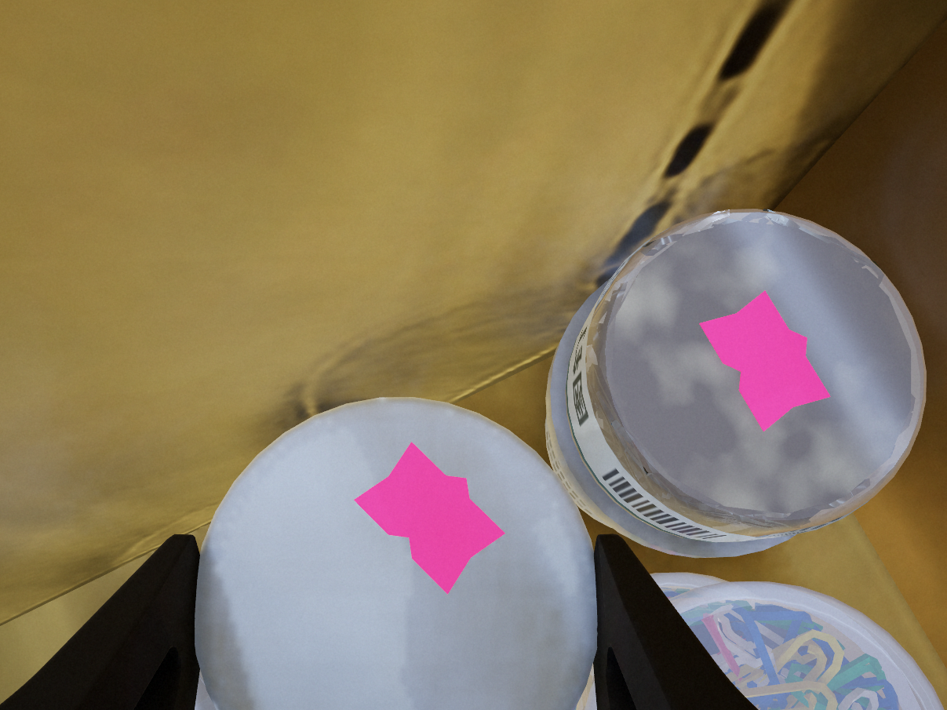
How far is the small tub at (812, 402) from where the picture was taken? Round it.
Approx. 5 in
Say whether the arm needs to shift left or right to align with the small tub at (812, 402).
Right
